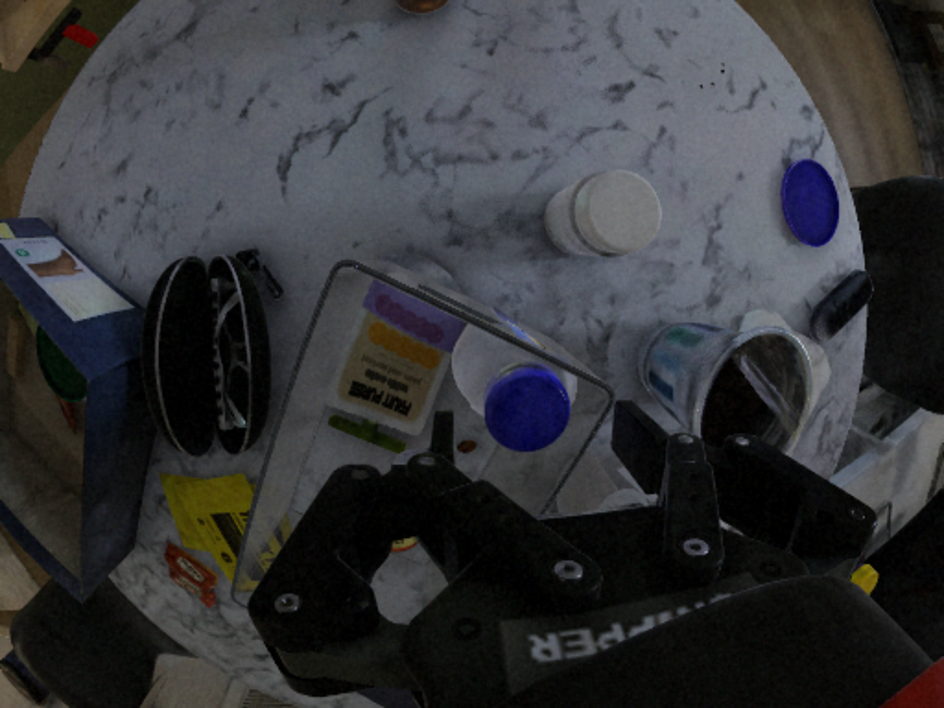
> Figure out the distance from the fingertips to the blue lid at (821, 216).
39.0 centimeters
> which direction should the robot hand go, and how much, to face the white pill bottle at (563, 229) straight on
3.9 centimeters to the right, 8.2 centimeters up
> wrist cam says up or down from the gripper's centerline for the red packet at (196, 568)?
Down
